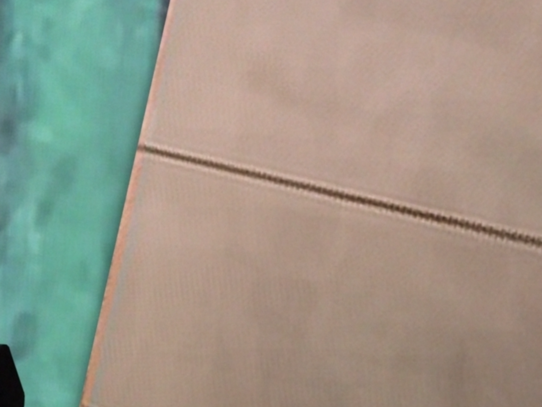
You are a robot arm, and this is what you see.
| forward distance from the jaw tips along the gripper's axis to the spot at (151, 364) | 67mm. |
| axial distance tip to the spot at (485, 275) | 61mm. |
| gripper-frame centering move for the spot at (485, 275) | Right 54mm; down 38mm. |
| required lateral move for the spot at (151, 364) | Left. |
